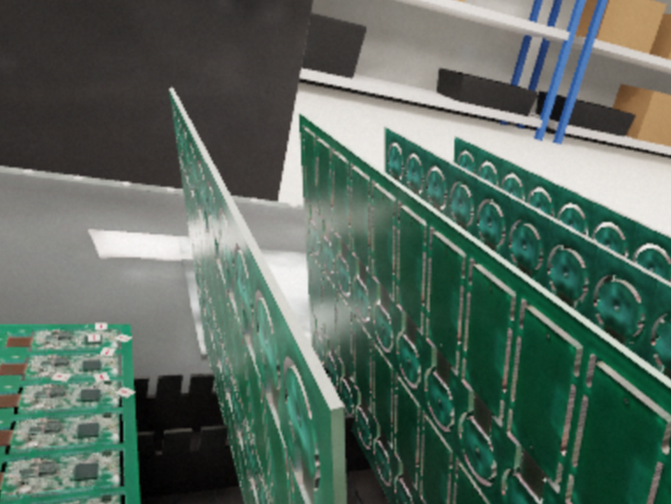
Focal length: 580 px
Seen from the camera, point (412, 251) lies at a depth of 6.7 in.
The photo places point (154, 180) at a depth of 28.2 in.
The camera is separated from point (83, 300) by 15.1 in.
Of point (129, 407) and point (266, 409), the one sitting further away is point (129, 407).
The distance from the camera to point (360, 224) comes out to 8.4 in.
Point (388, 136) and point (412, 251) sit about 4.9 in from each other.
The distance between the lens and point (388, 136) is 11.2 in.
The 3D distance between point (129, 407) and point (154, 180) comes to 20.2 in.
